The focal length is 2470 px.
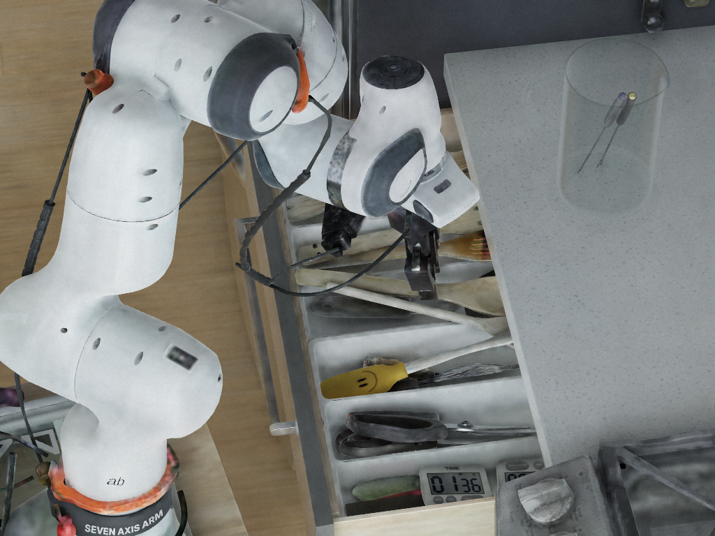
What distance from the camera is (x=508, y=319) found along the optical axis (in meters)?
2.863

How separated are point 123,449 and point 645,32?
39.80 inches

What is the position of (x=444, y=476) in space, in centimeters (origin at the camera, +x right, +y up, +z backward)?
(10.0, -24.0, -283.9)

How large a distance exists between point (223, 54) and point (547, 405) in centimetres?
64.5

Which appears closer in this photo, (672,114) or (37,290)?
(37,290)

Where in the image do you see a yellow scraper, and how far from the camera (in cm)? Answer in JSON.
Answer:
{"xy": [357, 386], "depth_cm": 292.9}

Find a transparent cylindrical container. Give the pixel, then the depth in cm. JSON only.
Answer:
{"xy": [584, 185], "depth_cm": 287.8}

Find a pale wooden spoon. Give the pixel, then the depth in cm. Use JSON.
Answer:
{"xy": [496, 329], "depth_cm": 294.7}

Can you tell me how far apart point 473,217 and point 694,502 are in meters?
0.558

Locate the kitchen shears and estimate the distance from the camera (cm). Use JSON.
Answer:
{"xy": [373, 423], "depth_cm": 285.4}

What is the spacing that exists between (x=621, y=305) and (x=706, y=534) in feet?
1.042

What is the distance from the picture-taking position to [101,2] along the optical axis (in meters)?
4.534

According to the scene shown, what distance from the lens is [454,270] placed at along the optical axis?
3.038 m

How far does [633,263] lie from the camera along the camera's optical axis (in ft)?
9.458

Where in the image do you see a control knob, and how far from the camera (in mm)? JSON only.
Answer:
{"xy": [548, 507], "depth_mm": 2612}

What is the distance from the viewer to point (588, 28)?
312.9cm

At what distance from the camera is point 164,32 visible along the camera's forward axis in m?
2.346

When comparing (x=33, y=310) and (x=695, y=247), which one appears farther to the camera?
(x=695, y=247)

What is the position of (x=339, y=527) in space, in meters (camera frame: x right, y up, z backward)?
(-0.020, -0.287, -2.729)

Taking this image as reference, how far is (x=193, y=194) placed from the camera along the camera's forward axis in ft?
7.982

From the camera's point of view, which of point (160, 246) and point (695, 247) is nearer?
point (160, 246)

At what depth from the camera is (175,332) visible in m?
2.455

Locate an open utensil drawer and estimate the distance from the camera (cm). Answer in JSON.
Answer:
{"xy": [310, 476], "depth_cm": 273.1}
